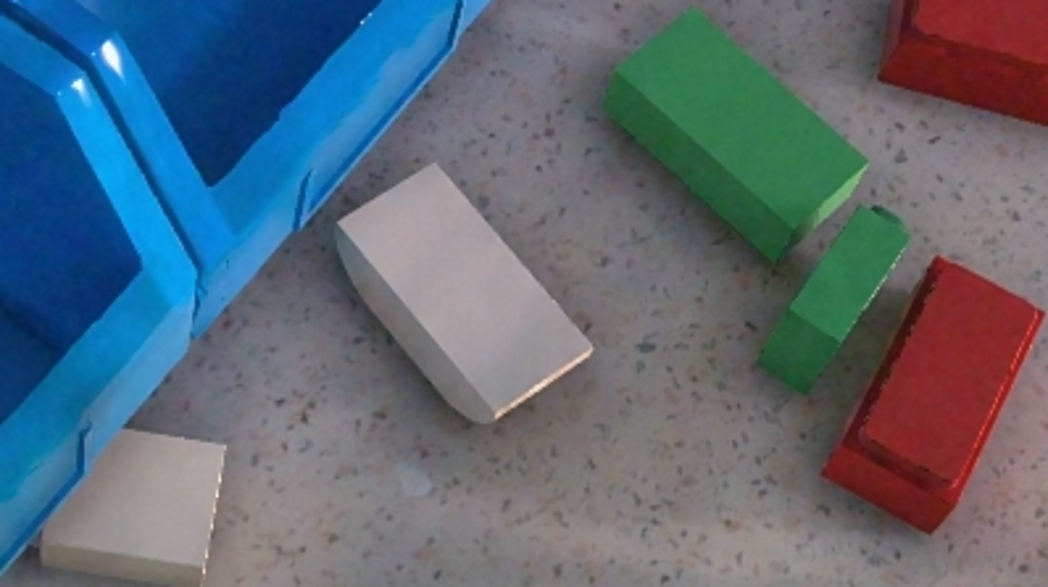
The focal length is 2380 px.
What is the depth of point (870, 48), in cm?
67.1
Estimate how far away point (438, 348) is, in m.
0.580
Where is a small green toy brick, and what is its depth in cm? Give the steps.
Location: (846, 256)
Opposite edges: (778, 378), (890, 213)
Span in the image = √((890 - 778)² + (378 - 213)²) = 199 px
Physical span ≈ 5.1 cm
Depth = focal length · physical span / span in the image = 2380 · 5.1 / 199 = 61.0 cm
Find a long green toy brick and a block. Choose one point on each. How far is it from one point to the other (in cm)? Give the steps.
Long green toy brick: at (722, 156), depth ≈ 61.7 cm
Block: at (470, 296), depth ≈ 58.7 cm
Gap in the image plane ≈ 7.5 cm
Depth gap = 61.7 - 58.7 = 3.0 cm
Total distance = √(gap in the image plane² + depth gap²) = √(7.5² + 3.0²) = 8.1 cm
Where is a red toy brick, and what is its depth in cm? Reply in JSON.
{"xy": [1004, 40], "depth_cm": 64.8}
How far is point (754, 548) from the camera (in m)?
0.591
